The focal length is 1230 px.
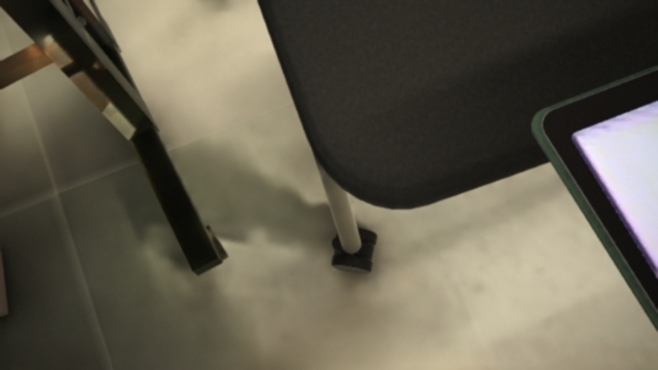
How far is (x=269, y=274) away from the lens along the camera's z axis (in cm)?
151.1

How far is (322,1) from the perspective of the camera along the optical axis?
1078 millimetres

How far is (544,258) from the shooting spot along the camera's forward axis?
147.6 centimetres

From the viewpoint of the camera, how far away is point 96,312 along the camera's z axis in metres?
1.52

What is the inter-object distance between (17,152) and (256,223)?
1.086 feet

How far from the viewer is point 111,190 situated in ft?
5.13

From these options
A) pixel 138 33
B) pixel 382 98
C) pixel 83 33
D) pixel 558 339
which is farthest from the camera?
pixel 138 33

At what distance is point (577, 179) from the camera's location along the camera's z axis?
795 mm

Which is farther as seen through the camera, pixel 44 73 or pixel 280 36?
pixel 44 73

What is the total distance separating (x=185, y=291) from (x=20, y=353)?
0.22 meters

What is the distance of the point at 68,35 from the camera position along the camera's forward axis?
1.19 m

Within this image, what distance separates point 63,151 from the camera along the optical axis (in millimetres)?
1584

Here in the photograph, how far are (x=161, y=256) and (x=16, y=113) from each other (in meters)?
0.28

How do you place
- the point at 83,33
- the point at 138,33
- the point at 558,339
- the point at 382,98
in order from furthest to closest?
the point at 138,33 > the point at 558,339 > the point at 83,33 > the point at 382,98

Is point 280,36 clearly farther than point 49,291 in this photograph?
No

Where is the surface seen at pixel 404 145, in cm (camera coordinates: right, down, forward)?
(6.6, -3.4, 106.8)

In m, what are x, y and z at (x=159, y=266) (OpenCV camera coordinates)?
(-0.211, 0.102, 1.530)

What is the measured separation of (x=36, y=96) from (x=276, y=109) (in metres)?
0.32

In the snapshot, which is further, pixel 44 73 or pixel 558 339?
pixel 44 73

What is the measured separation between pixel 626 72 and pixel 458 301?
48.4cm

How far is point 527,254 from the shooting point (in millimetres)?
1480

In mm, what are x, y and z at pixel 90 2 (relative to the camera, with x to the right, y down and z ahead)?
(-292, -224, 1505)

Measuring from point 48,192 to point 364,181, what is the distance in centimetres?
63.6
